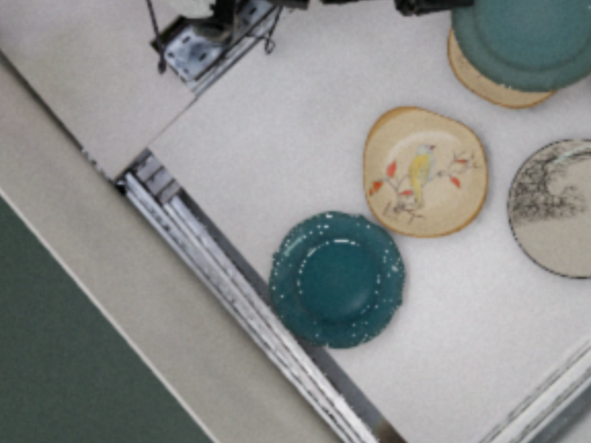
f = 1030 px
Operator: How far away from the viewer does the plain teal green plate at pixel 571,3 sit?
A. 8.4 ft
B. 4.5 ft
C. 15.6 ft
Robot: B.
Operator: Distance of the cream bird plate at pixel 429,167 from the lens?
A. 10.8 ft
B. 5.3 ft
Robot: B.
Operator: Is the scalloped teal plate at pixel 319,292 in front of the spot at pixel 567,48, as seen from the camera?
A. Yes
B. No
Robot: B.
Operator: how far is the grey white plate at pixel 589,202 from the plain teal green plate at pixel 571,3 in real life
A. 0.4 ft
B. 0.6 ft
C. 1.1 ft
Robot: C.
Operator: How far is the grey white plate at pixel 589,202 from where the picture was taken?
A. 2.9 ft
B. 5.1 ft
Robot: B.
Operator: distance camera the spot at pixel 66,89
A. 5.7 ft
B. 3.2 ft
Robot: A.
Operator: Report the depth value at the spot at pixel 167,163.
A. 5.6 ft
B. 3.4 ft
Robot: A.
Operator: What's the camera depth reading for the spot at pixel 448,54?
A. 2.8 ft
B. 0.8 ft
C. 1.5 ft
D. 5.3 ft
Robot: D.
